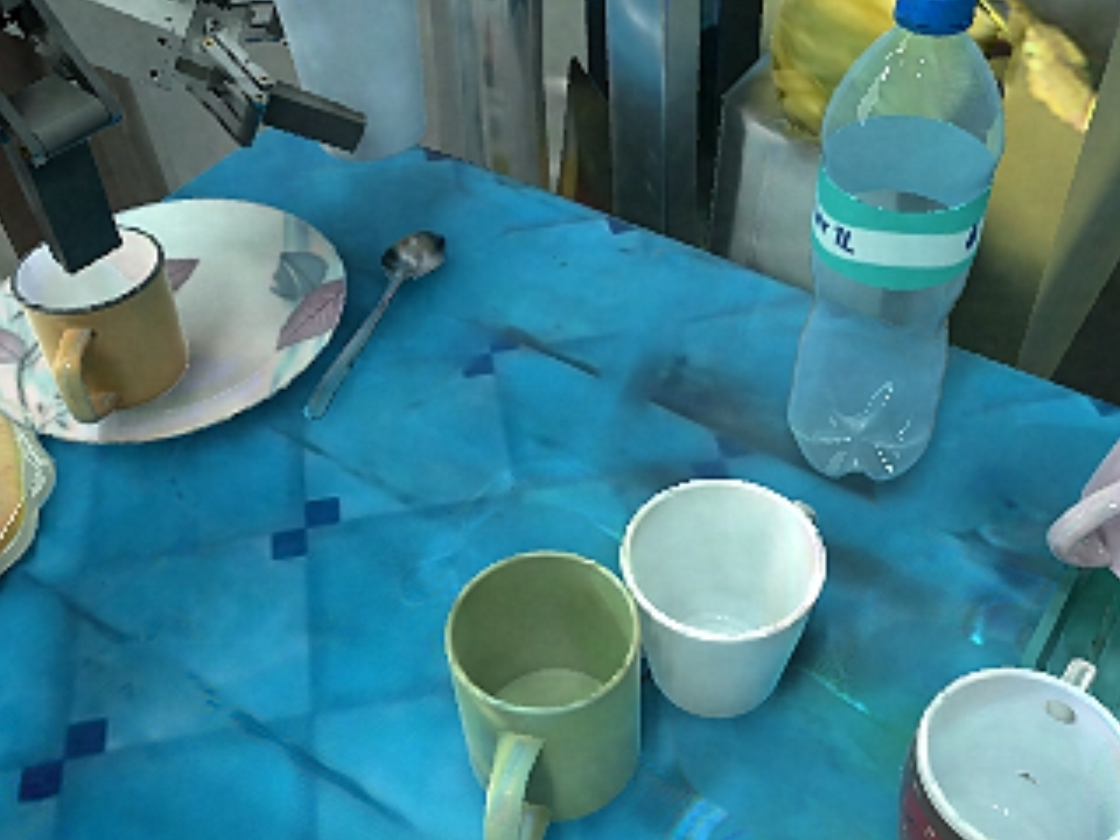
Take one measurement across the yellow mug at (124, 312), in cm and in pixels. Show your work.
Actual size: about 7.9 cm
Edges: (38, 343), (174, 295)
Size in the image = sqrt((174 - 38)^2 + (343 - 295)^2) = 144 px
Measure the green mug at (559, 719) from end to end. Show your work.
Actual size: about 11.9 cm
Edges: (527, 553), (578, 818)
Size in the image = sqrt((578 - 527)^2 + (818 - 553)^2) = 270 px
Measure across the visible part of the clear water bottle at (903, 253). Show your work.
Actual size: about 7.3 cm
Edges: (812, 243), (972, 262)
Size in the image = sqrt((972 - 812)^2 + (262 - 243)^2) = 161 px
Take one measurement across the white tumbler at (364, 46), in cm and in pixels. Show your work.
Actual size: about 7.5 cm
Edges: (294, 58), (419, 38)
Size in the image = sqrt((419 - 294)^2 + (58 - 38)^2) = 127 px
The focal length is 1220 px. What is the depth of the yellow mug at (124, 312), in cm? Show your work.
Depth = focal length * actual size / size in the image = 1220 * 7.9 / 144 = 66.9 cm
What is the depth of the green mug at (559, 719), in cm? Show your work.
Depth = focal length * actual size / size in the image = 1220 * 11.9 / 270 = 53.8 cm
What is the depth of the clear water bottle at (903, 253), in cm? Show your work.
Depth = focal length * actual size / size in the image = 1220 * 7.3 / 161 = 55.3 cm
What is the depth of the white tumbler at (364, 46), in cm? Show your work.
Depth = focal length * actual size / size in the image = 1220 * 7.5 / 127 = 72.0 cm
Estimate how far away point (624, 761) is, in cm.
53.5
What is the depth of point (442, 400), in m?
0.734
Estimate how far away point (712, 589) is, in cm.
60.2
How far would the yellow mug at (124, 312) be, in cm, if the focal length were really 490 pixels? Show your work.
Depth = focal length * actual size / size in the image = 490 * 7.9 / 144 = 26.9 cm
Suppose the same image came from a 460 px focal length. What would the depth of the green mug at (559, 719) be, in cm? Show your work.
Depth = focal length * actual size / size in the image = 460 * 11.9 / 270 = 20.3 cm
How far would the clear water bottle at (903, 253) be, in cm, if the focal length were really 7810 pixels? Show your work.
Depth = focal length * actual size / size in the image = 7810 * 7.3 / 161 = 354.1 cm
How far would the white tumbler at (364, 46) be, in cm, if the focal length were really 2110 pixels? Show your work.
Depth = focal length * actual size / size in the image = 2110 * 7.5 / 127 = 124.6 cm
